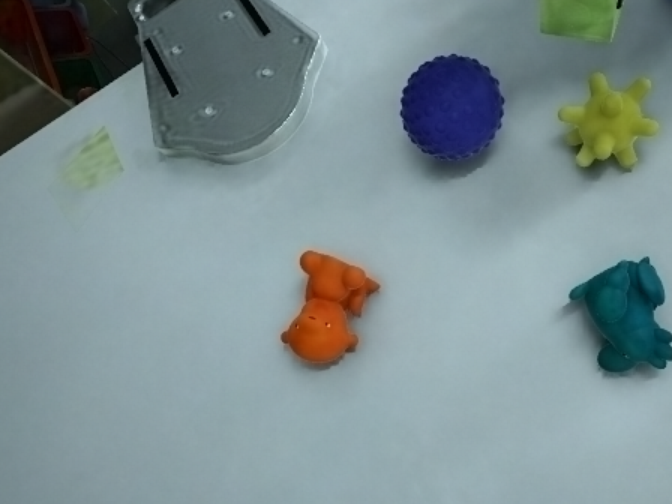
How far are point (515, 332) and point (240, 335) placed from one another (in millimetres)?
231

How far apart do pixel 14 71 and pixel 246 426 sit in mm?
799

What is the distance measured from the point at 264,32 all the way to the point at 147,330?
314mm

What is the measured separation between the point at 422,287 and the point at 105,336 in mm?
297

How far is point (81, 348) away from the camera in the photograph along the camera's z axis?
0.576 meters

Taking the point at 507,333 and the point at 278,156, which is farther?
the point at 278,156

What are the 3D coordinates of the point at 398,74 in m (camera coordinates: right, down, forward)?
(0.060, -0.171, 0.565)

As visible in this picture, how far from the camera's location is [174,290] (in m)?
0.564

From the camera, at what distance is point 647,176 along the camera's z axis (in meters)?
0.451

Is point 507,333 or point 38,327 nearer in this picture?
point 507,333

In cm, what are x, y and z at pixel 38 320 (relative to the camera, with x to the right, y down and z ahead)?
(-28.3, 6.4, 60.5)

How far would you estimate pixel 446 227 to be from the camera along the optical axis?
1.623 feet

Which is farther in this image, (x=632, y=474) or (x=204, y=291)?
(x=204, y=291)

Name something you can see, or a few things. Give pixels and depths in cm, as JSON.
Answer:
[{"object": "orange toy", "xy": [312, 338], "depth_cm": 46.4}, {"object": "grey metal plate", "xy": [195, 36], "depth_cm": 64.0}, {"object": "yellow spiky toy", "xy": [605, 128], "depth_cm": 42.8}, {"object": "purple ball", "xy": [470, 104], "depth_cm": 44.1}, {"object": "light green cube", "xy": [578, 9], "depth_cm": 41.0}]

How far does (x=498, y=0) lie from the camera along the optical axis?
555 mm

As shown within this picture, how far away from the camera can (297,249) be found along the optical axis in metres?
0.535

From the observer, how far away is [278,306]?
52.3cm

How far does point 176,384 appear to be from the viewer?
53.0 centimetres
